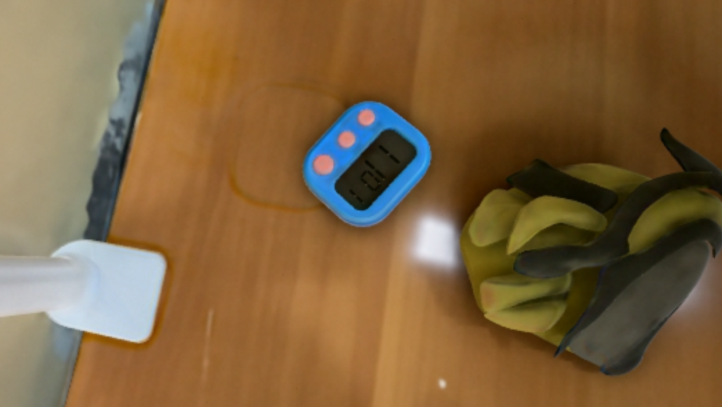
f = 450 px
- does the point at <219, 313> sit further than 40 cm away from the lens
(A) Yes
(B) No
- B
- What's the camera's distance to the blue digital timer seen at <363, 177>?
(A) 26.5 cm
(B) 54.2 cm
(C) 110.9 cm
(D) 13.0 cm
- A
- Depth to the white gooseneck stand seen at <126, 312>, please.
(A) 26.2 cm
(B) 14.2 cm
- A
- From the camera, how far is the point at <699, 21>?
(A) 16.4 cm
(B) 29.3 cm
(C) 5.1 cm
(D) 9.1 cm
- B
